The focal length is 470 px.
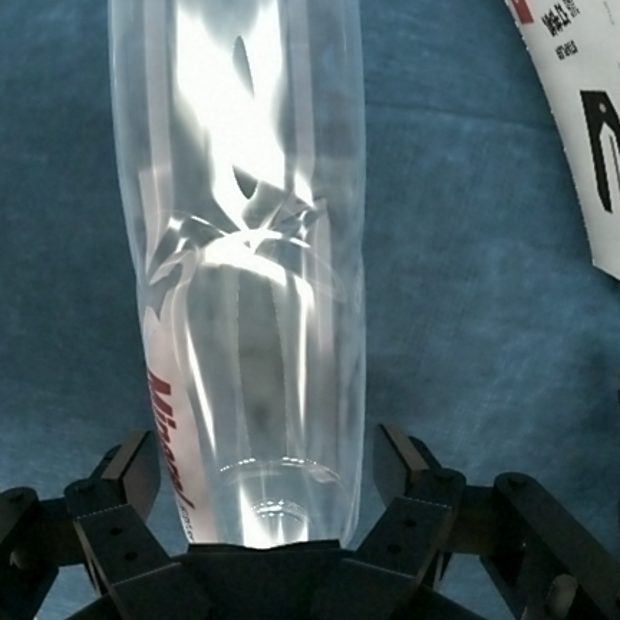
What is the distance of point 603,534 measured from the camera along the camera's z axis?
22.8 cm

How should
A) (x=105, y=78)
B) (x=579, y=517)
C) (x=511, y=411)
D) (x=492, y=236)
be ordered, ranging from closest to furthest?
(x=105, y=78) < (x=492, y=236) < (x=511, y=411) < (x=579, y=517)

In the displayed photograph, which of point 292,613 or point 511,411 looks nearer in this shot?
point 292,613

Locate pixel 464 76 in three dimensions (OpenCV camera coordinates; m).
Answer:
(0.051, -0.078, 0.136)

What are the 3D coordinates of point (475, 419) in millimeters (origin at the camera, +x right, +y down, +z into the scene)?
(70, 45, 183)

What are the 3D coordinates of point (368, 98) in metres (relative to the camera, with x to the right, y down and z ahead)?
(0.019, -0.067, 0.137)

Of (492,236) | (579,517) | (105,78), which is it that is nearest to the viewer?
(105,78)

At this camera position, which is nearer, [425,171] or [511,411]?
[425,171]

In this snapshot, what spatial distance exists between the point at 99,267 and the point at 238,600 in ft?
0.390

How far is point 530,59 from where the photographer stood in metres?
0.135

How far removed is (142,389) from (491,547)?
130 millimetres

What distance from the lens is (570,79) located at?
0.119 metres

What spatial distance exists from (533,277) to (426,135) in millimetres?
67

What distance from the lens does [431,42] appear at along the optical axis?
0.132 meters

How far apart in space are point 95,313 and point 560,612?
0.527 feet

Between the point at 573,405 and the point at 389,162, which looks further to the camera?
the point at 573,405

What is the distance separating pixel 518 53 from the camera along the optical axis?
0.134 meters

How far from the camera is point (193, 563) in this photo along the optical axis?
0.076 metres

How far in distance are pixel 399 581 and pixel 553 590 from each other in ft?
0.106

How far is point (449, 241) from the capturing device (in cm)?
15.6

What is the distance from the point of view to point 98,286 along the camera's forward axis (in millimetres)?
149

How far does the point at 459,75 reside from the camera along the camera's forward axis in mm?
136

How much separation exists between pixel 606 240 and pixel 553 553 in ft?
0.388
